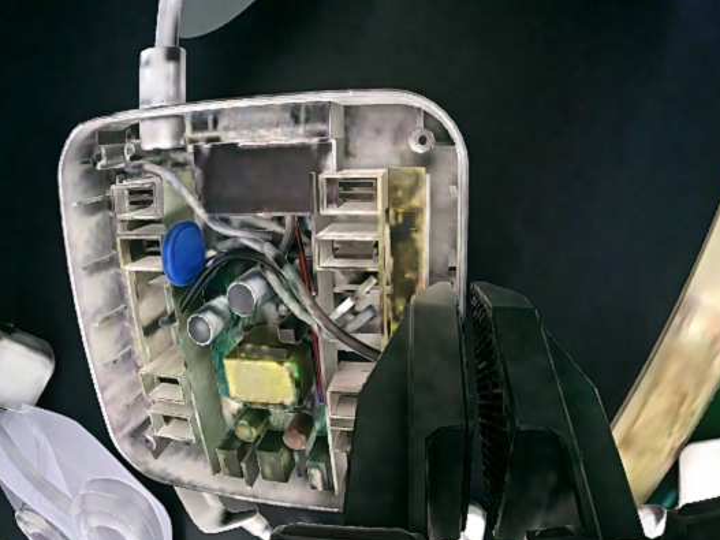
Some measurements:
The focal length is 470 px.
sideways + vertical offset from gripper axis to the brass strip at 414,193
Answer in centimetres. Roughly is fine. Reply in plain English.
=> It's 1 centimeter to the left and 2 centimeters up.
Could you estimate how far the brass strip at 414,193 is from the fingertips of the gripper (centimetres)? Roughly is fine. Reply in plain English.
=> Around 2 centimeters to the brass strip at 414,193.
